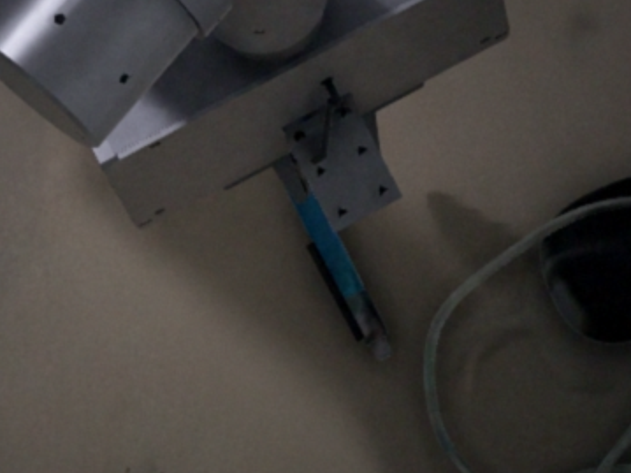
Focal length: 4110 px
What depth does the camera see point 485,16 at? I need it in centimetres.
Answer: 141 cm
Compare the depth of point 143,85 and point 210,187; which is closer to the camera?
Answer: point 143,85
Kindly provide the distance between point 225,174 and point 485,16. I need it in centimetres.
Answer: 11 cm
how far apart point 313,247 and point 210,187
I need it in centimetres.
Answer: 15 cm
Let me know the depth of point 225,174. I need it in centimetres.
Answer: 143 cm
